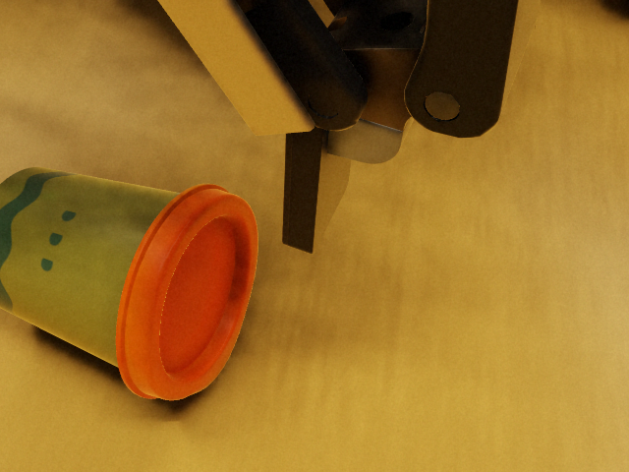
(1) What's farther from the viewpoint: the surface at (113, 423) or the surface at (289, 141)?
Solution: surface at (113, 423)
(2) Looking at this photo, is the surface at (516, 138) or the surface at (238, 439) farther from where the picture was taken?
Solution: surface at (516, 138)
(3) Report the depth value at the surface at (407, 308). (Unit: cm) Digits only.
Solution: 22.5
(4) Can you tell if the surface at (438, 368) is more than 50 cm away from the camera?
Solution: No
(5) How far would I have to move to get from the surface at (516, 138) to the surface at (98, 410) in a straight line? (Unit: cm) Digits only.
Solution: 15.9
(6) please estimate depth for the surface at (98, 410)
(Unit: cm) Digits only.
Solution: 20.1
